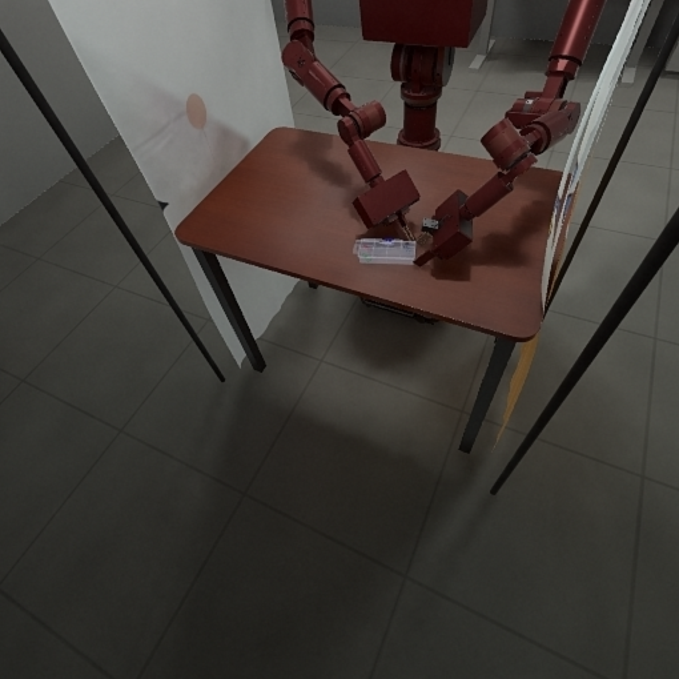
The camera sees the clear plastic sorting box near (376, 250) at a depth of 1.0 meters.
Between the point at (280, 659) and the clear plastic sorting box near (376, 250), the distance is 1.2 meters.
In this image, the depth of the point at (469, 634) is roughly 1.2 meters.
